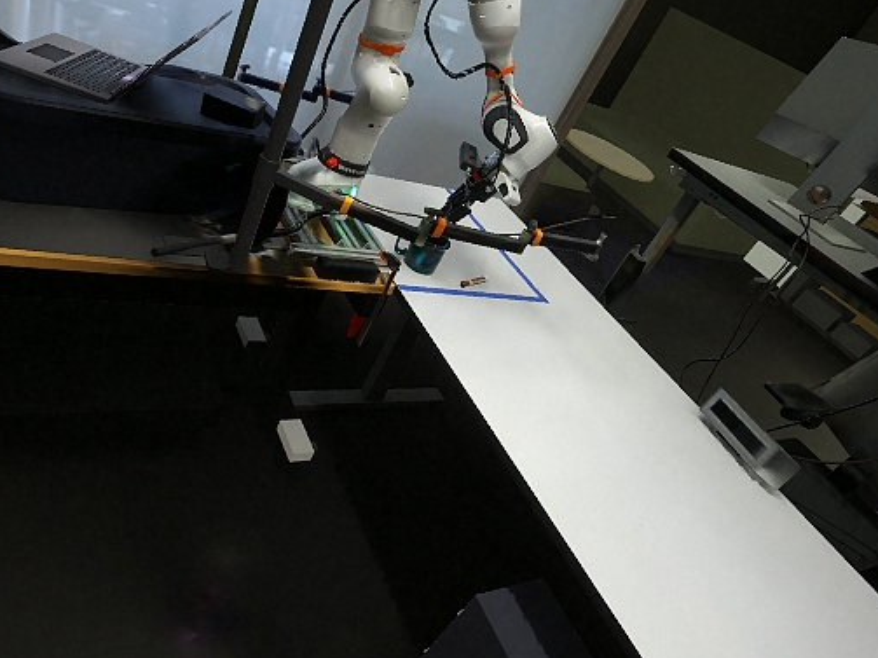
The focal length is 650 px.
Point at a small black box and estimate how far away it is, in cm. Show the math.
Pixel: (220, 109)
Endpoints: (202, 96), (261, 119)
Apparent size = √((261 − 202)² + (119 − 96)²) = 63 px
True size ≈ 13.1 cm
Distance from the camera = focal length × true size ÷ apparent size = 650 × 13.1 ÷ 63 = 135.2 cm
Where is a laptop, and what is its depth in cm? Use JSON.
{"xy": [44, 63], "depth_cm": 127.1}
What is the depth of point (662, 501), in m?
1.339
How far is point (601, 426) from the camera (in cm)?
146.9
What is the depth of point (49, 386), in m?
1.602
